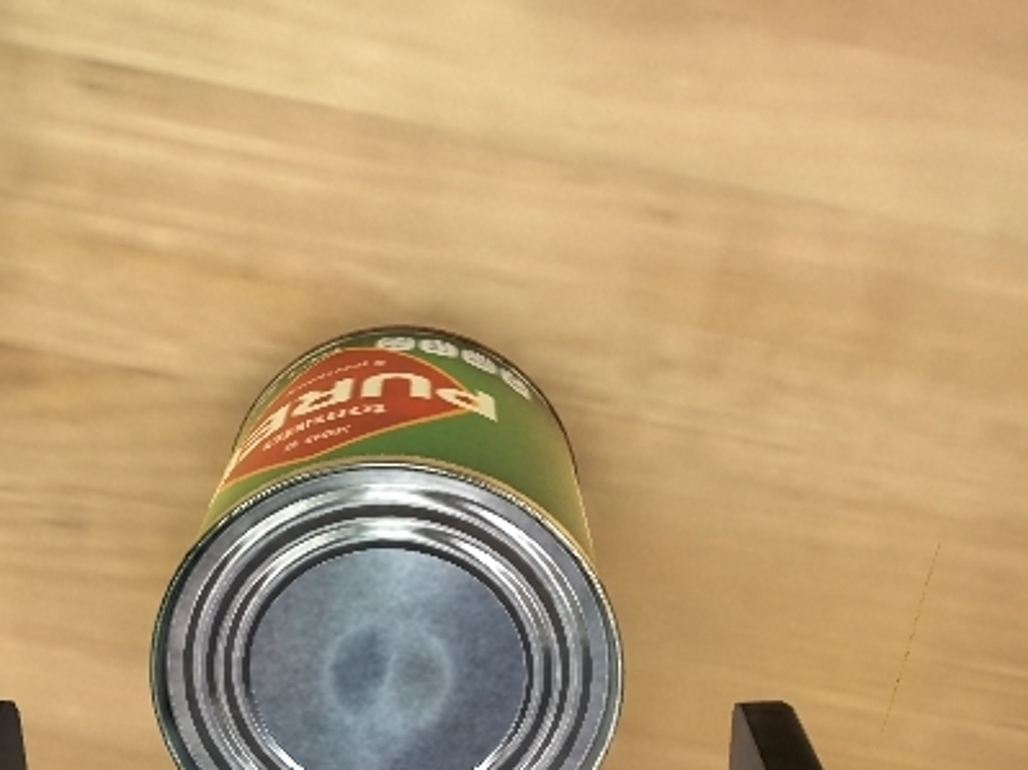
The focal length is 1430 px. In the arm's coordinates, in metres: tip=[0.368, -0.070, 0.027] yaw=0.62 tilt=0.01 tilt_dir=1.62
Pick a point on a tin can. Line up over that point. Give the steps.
Tin can: pixel (436, 606)
Spot straight below the gripper: (387, 645)
Error right in the image ≈ 0.007 m
Error up in the image ≈ 0.006 m
Image right, in the arm's axes = (cos(yaw), sin(yaw)) = (cos(0.62), sin(0.62)) = (0.814, 0.581)
Image up, in the arm's axes = (-sin(yaw), cos(yaw)) = (-0.581, 0.814)
Move = error right · image right + error up · image up = 0.007 · (0.814, 0.581) + 0.006 · (-0.581, 0.814) = (0.002, 0.009) m
Goal = tip + move = (0.368, -0.070) + (0.002, 0.009) = (0.370, -0.061) m
Distance to move = √(0.002² + 0.009²) = 0.009 m
Lined up before the move (within 0.02 m)? 0.009 < 0.02, so yes
